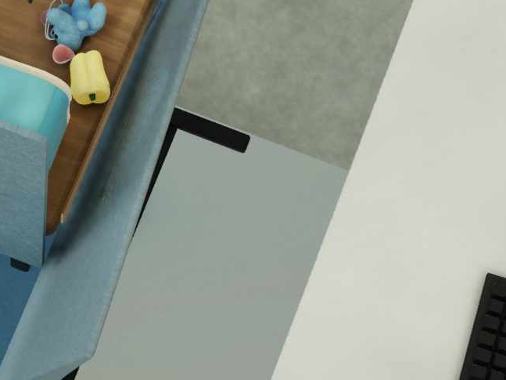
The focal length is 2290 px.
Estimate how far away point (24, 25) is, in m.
2.623
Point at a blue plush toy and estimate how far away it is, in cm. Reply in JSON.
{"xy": [70, 26], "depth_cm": 258.8}
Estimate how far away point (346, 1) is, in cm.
339.3
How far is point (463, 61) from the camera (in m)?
2.576
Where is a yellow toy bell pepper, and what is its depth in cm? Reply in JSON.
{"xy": [98, 92], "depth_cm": 256.0}
